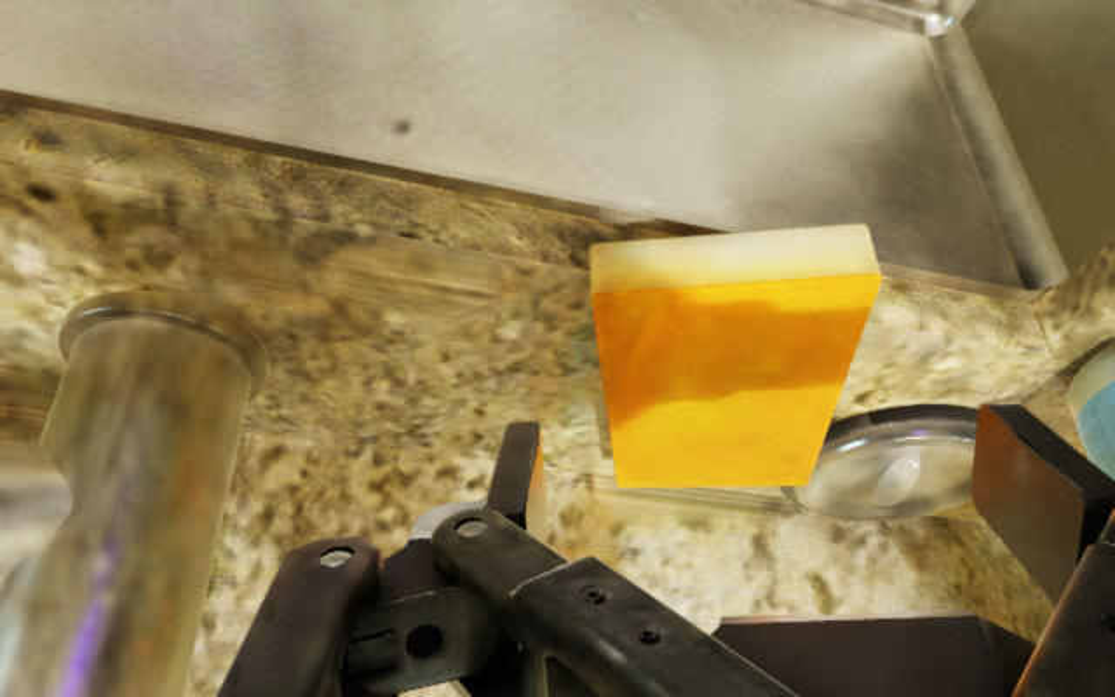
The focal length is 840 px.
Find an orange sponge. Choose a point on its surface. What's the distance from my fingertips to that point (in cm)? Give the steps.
Where the fingertips would meet: pixel (745, 431), depth: about 17.5 cm
Orange sponge: pixel (696, 323), depth: about 21.2 cm
Ahead = object depth - fingertip depth = 21.2 - 17.5 = 3.7 cm
Right of the fingertips: about -0.4 cm
Down from the fingertips: about -2.4 cm
Distance = sqrt(ahead^2 + right^2 + down^2) = sqrt(3.7^2 + (-0.4)^2 + (-2.4)^2) = 4.4 cm
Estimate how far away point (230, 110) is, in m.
0.213
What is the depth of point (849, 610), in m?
0.327
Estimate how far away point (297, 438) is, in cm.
30.3
